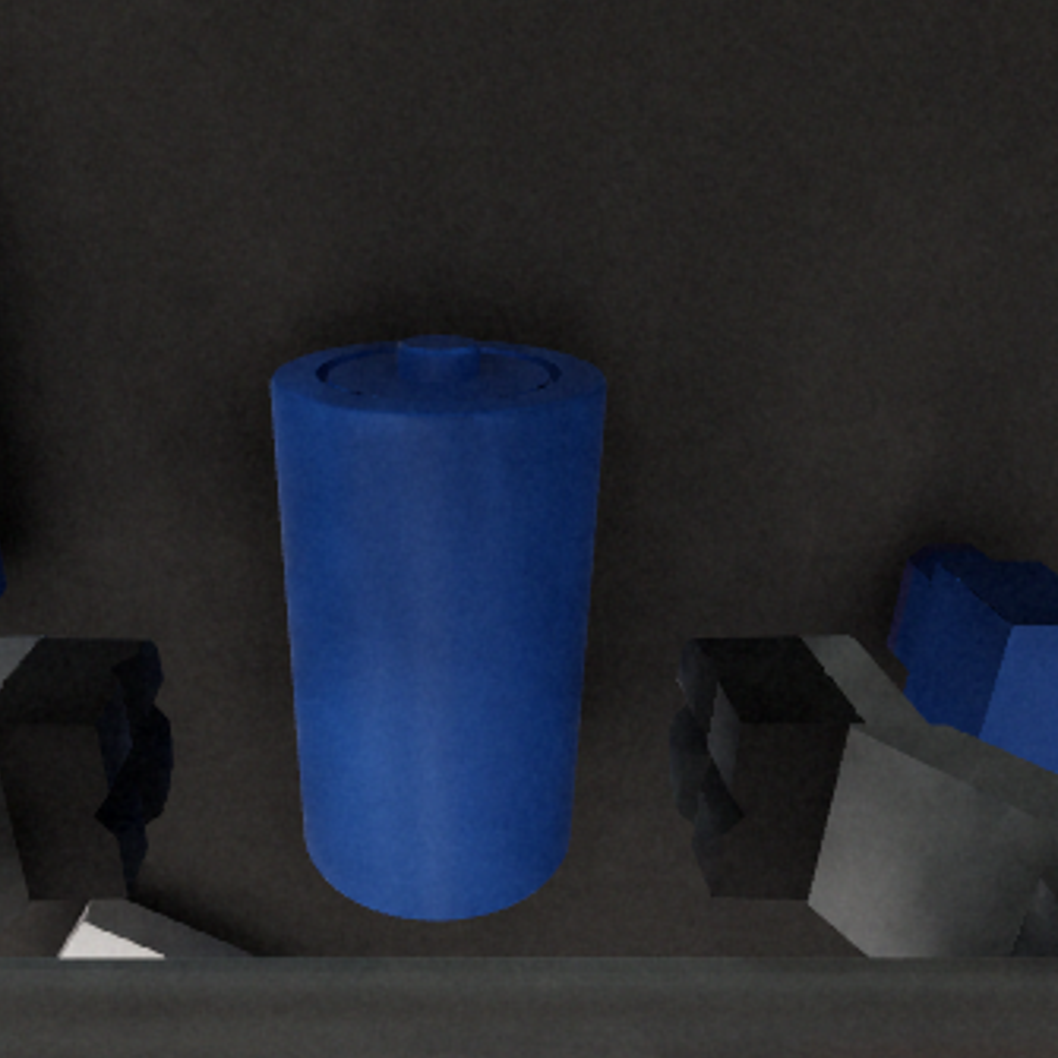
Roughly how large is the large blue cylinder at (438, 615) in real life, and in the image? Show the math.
Real span ≈ 6.2 cm
Edge pixels: (438, 335), (438, 918)
Apparent span = 918 - 335 = 583 px
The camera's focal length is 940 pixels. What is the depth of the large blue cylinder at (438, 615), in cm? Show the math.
Distance = focal length × real span / apparent span = 940 × 6.2 / 583 = 10.0 cm
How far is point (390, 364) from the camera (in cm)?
9.9
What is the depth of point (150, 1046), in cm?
3.6
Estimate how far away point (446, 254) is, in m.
0.108
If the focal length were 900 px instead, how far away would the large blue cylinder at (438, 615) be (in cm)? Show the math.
Distance = focal length × real span / apparent span = 900 × 6.2 / 583 = 9.6 cm
